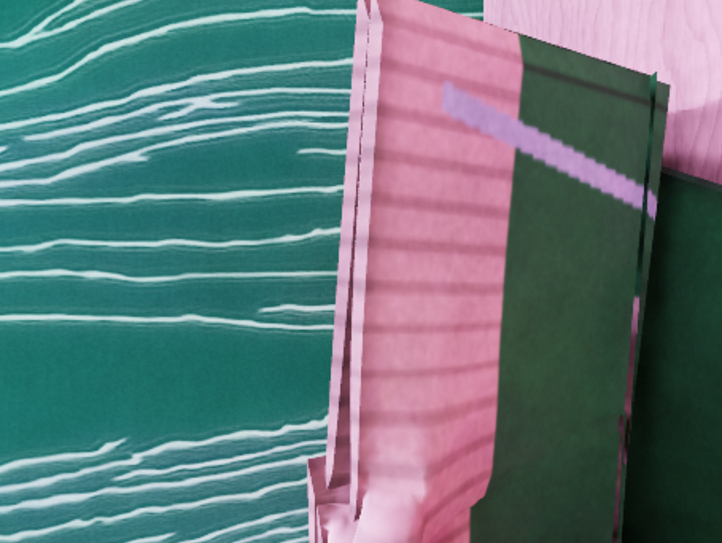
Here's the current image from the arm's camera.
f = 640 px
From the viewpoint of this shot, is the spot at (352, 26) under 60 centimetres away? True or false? True
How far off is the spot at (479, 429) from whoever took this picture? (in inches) Around 4.6 inches
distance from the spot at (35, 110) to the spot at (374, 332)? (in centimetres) Around 27.5 centimetres
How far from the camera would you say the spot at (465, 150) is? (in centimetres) Around 11.3 centimetres
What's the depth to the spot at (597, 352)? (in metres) Around 0.138 metres
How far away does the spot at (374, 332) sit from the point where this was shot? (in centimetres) Around 10.5 centimetres
